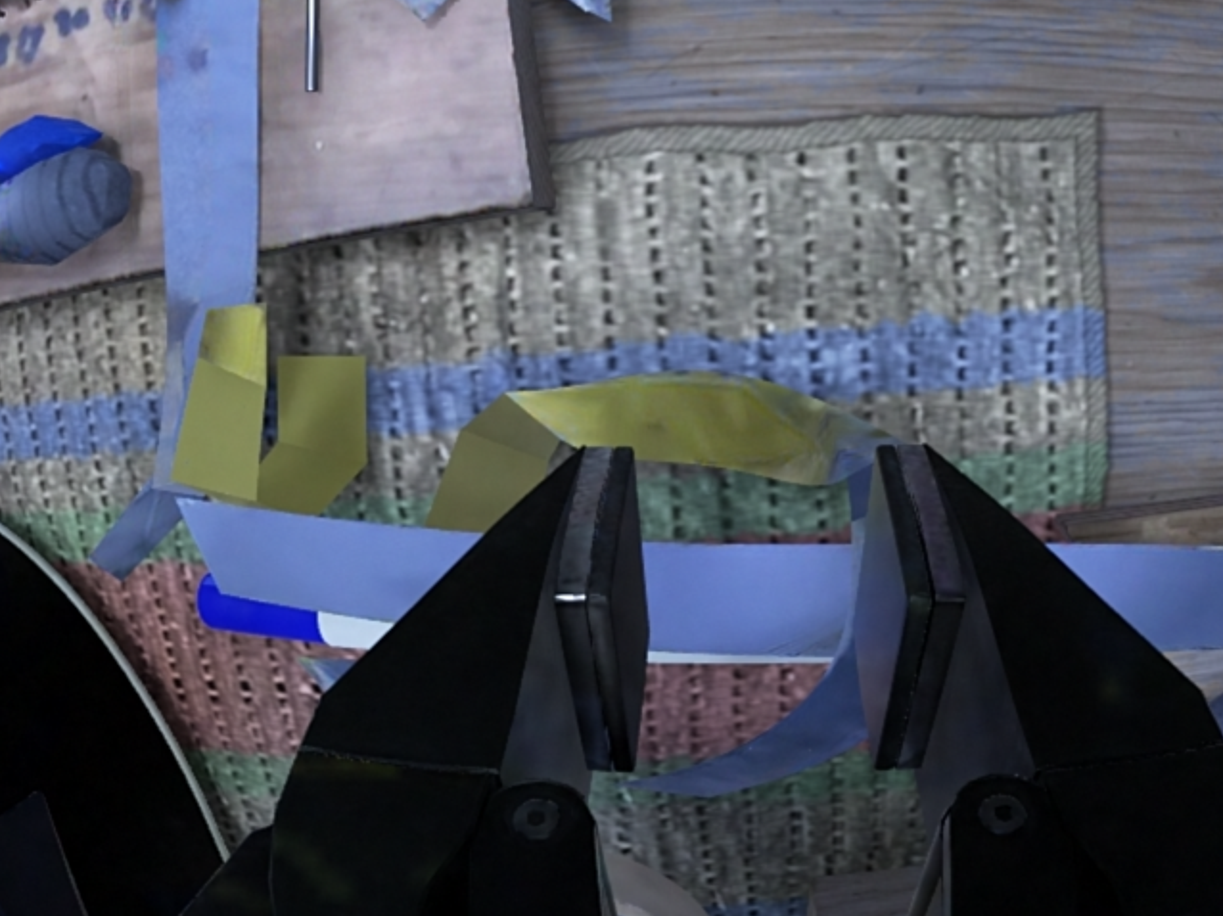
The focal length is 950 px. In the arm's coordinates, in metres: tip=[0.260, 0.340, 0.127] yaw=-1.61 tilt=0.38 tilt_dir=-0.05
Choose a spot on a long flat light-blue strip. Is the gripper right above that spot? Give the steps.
Long flat light-blue strip: pixel (338, 562)
Where the gripper would land: (741, 450)
Gap right in the picture ≈ -0.067 m
Gap up in the picture ≈ -0.021 m
Picture right, in the arm's axes = (cos(yaw), sin(yaw)) = (cos(-1.61), sin(-1.61)) = (-0.039, -0.999)
Picture up, in the arm's axes = (-sin(yaw), cos(yaw)) = (0.999, -0.039)
Move = gap right × picture right + gap up × picture up = -0.067 × (-0.039, -0.999) + (-0.021) × (0.999, -0.039) = (-0.018, 0.068) m
Target = tip + move = (0.260, 0.340) + (-0.018, 0.068) = (0.242, 0.408) m
Length of the move = √((-0.018)² + 0.068²) = 0.070 m
Lined up (within 0.02 m)? 0.070 ≥ 0.02, so no
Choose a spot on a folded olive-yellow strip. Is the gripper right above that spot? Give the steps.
Folded olive-yellow strip: pixel (328, 411)
Where the gripper would land: (741, 450)
Gap right in the picture ≈ -0.083 m
Gap up in the picture ≈ -0.002 m
Picture right, in the arm's axes = (cos(yaw), sin(yaw)) = (cos(-1.61), sin(-1.61)) = (-0.039, -0.999)
Picture up, in the arm's axes = (-sin(yaw), cos(yaw)) = (0.999, -0.039)
Move = gap right × picture right + gap up × picture up = -0.083 × (-0.039, -0.999) + (-0.002) × (0.999, -0.039) = (0.001, 0.083) m
Target = tip + move = (0.260, 0.340) + (0.001, 0.083) = (0.261, 0.423) m
Length of the move = √(0.001² + 0.083²) = 0.083 m
Lined up (within 0.02 m)? 0.083 ≥ 0.02, so no
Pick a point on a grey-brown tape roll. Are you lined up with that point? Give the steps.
Grey-brown tape roll: pixel (658, 909)
Where the gripper would land: (741, 450)
Gap right in the picture ≈ -0.017 m
Gap up in the picture ≈ -0.114 m
Picture right, in the arm's axes = (cos(yaw), sin(yaw)) = (cos(-1.61), sin(-1.61)) = (-0.039, -0.999)
Picture up, in the arm's axes = (-sin(yaw), cos(yaw)) = (0.999, -0.039)
Move = gap right × picture right + gap up × picture up = -0.017 × (-0.039, -0.999) + (-0.114) × (0.999, -0.039) = (-0.113, 0.021) m
Target = tip + move = (0.260, 0.340) + (-0.113, 0.021) = (0.147, 0.361) m
Length of the move = √((-0.113)² + 0.021²) = 0.115 m
Lined up (within 0.02 m)? 0.115 ≥ 0.02, so no
